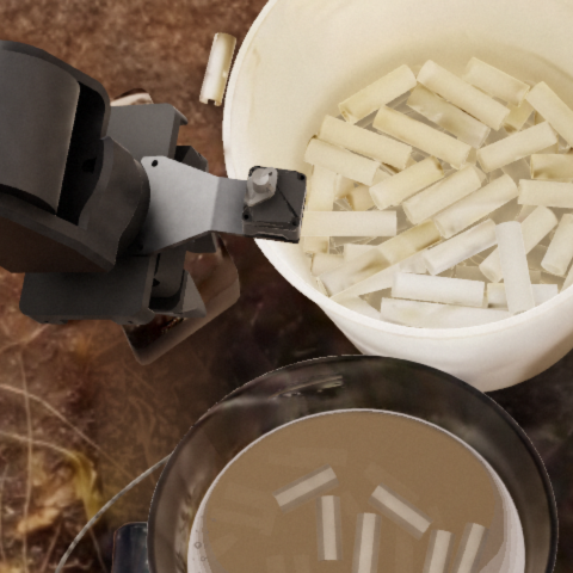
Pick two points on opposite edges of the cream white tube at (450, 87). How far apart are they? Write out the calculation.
Real size ≈ 6.9 cm
Opposite edges: (421, 69), (504, 121)
Apparent size = √((504 - 421)² + (121 - 69)²) = 98 px
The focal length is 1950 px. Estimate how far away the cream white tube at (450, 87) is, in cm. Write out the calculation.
Depth = focal length · real size / apparent size = 1950 · 6.9 / 98 = 137.3 cm
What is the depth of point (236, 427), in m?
1.297
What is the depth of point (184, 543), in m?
1.301
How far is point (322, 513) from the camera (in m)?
1.309
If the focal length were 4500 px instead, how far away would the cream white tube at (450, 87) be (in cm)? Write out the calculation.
Depth = focal length · real size / apparent size = 4500 · 6.9 / 98 = 316.8 cm
